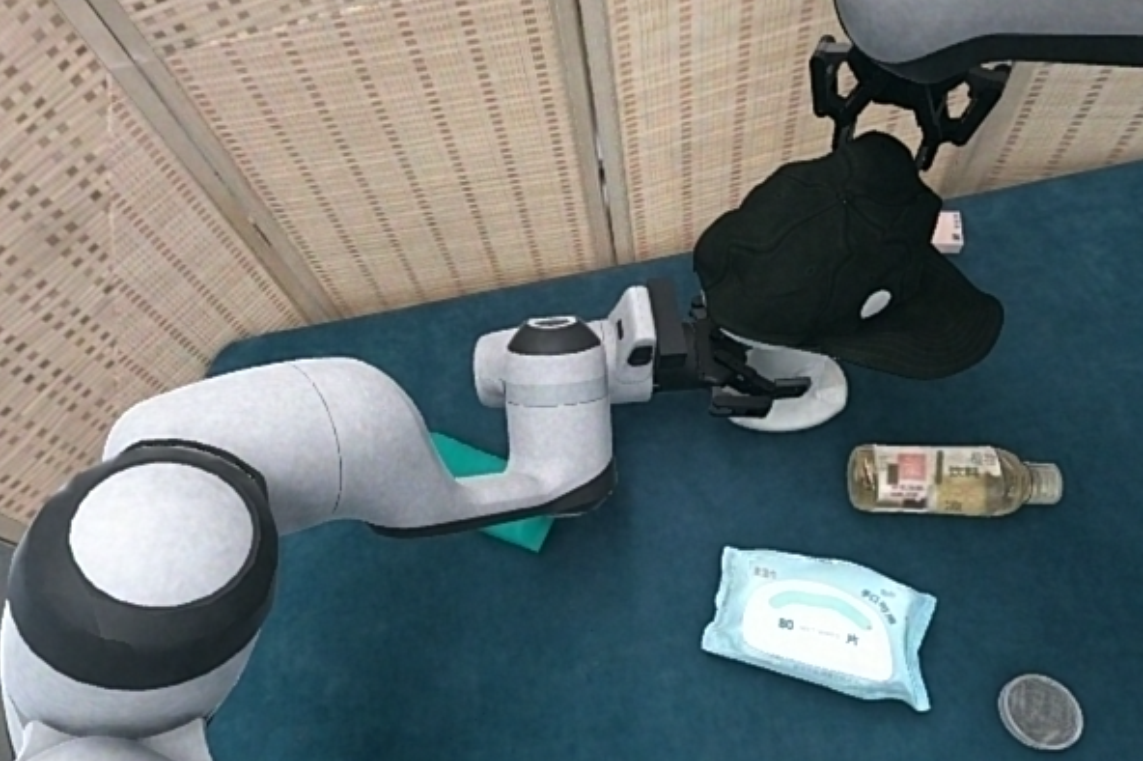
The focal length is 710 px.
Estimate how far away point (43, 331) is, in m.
0.805
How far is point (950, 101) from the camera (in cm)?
91.3
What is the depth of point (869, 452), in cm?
70.3
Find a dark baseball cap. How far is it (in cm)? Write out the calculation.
Pixel: (748, 257)
Edge pixels: (774, 170), (891, 374)
Apparent size = √((891 − 774)² + (374 − 170)²) = 235 px
Actual size ≈ 19.3 cm
Distance from the camera = focal length × actual size / apparent size = 710 × 19.3 / 235 = 58.3 cm
